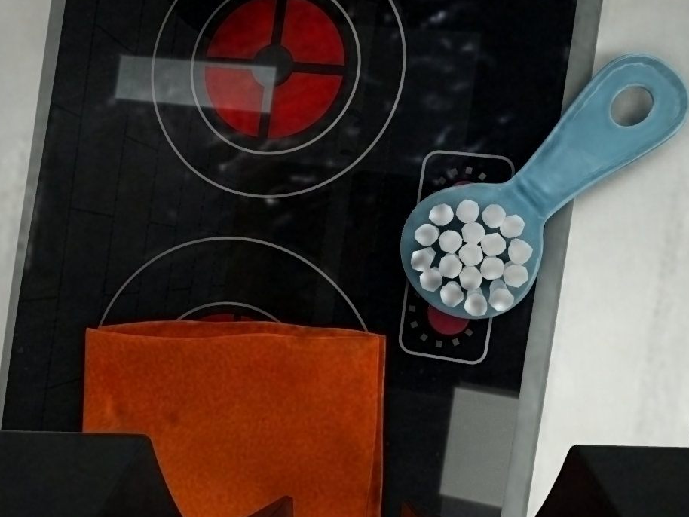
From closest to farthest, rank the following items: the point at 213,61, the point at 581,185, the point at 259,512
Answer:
1. the point at 259,512
2. the point at 581,185
3. the point at 213,61

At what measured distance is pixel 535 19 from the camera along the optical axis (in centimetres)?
15.5

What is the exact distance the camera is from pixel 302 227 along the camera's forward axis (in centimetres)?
16.7

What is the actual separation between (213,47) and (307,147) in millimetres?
50

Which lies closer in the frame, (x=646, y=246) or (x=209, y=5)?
(x=646, y=246)

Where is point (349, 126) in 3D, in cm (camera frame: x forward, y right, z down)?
(16.5, 0.2, -4.4)

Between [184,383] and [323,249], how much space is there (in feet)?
0.21

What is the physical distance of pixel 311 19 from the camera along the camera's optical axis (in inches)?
6.59

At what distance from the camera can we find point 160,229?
0.576 ft

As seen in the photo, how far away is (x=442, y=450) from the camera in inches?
6.19

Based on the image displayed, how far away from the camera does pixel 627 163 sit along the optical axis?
0.481ft

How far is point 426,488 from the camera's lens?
15.8cm

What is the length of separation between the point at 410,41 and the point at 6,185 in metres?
0.16

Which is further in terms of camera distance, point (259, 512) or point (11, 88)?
point (11, 88)

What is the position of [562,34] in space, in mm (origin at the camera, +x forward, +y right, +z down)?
(154, 69, -71)

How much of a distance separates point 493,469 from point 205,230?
0.411ft

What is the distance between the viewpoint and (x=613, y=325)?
0.503 ft

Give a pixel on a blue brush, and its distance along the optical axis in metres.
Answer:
[471, 243], 0.132 metres
